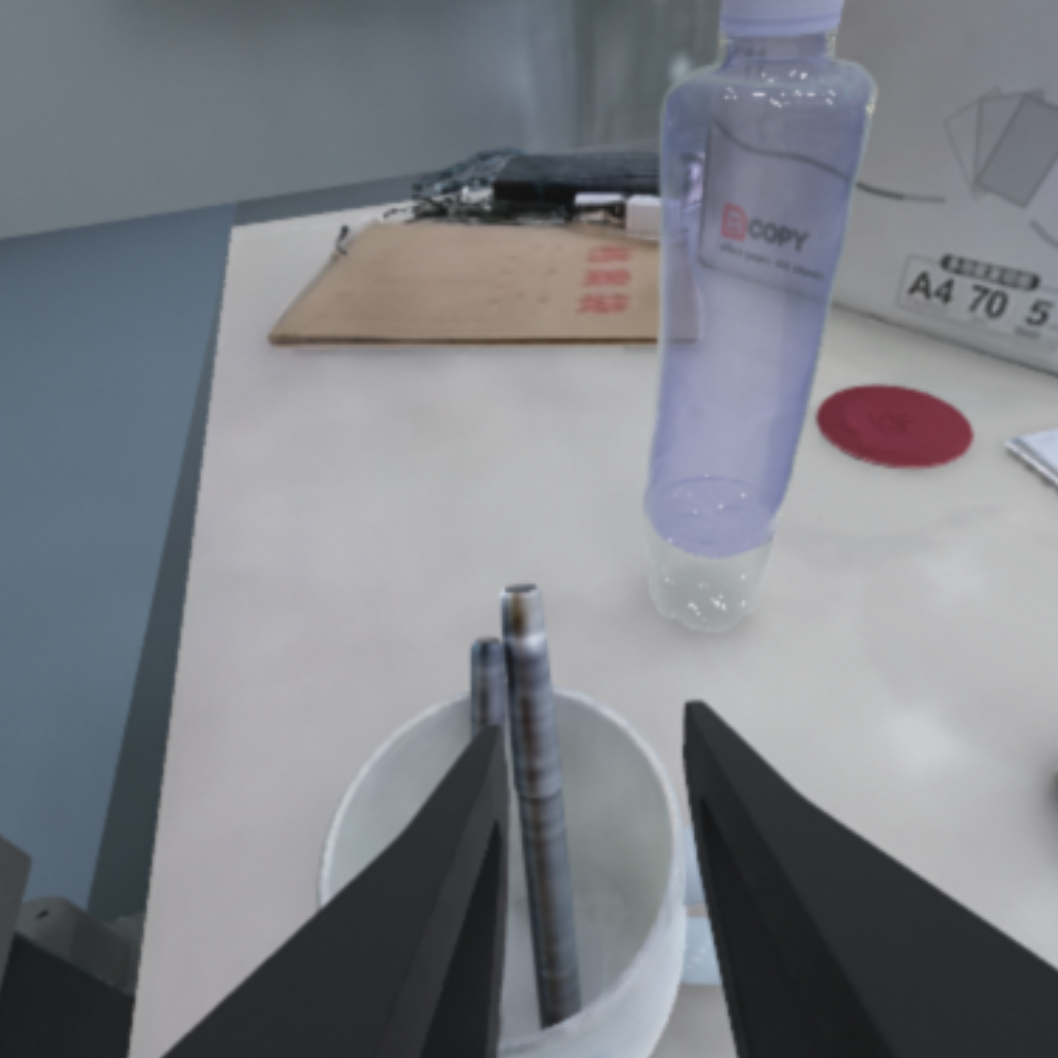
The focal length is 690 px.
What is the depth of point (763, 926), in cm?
9.1
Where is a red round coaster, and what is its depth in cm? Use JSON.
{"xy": [890, 438], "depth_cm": 41.6}
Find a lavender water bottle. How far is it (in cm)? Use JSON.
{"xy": [794, 114], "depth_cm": 17.3}
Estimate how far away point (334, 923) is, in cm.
6.4
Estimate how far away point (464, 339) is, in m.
0.53
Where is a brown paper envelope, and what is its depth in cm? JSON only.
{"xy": [416, 275], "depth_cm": 63.0}
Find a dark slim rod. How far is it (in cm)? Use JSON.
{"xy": [545, 842], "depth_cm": 17.7}
